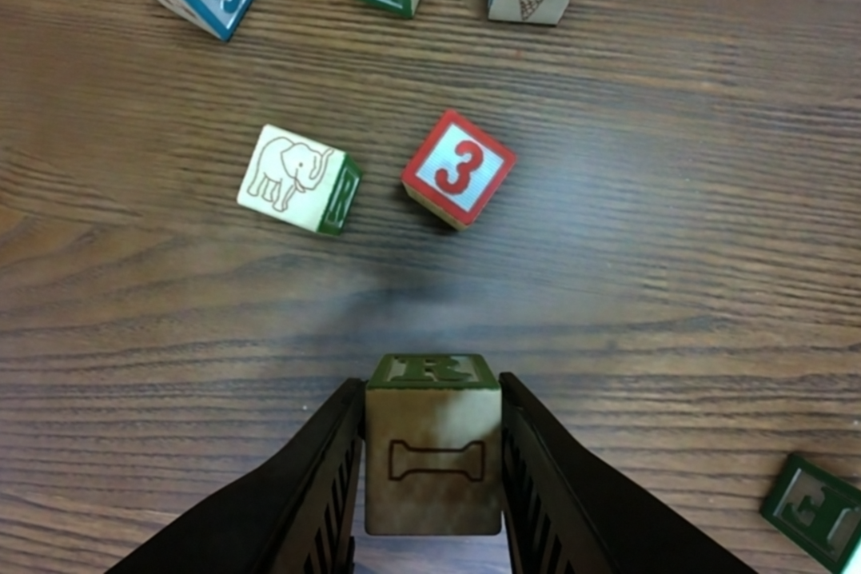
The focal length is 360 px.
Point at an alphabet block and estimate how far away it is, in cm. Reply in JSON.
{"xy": [453, 398], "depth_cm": 7.4}
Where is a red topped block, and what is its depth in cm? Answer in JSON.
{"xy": [442, 171], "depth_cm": 12.1}
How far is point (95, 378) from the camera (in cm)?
15.3
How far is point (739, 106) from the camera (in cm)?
15.0
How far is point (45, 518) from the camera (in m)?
0.153
